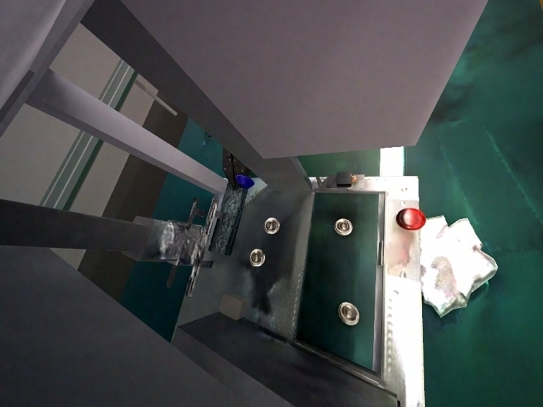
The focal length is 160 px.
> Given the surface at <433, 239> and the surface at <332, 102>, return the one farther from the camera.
the surface at <433, 239>
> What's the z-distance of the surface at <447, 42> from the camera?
60 mm
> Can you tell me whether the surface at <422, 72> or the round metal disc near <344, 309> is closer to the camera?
the surface at <422, 72>
